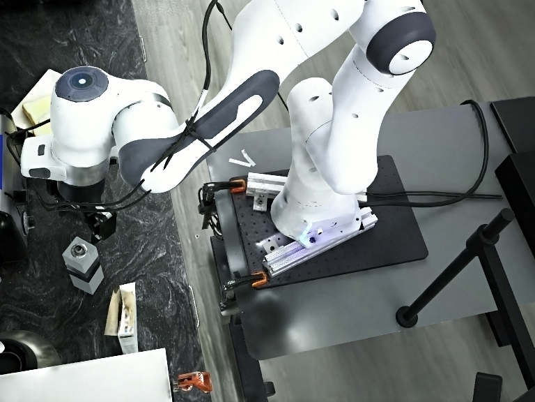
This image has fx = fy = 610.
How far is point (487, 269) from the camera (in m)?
1.057
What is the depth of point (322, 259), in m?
1.483
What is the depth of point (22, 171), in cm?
90.9
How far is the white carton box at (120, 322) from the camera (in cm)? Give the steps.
Real size ~ 11.8 cm
Opposite edges: (119, 285), (121, 348)
Apparent size = sqrt((121 - 119)**2 + (348 - 285)**2) = 63 px
Depth = focal length * real size / apparent size = 610 * 11.8 / 63 = 114.3 cm
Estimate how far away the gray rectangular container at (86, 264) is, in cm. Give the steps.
Real size ~ 6.3 cm
Opposite edges: (68, 271), (99, 260)
Apparent size = sqrt((99 - 68)**2 + (271 - 260)**2) = 33 px
Depth = focal length * real size / apparent size = 610 * 6.3 / 33 = 116.5 cm
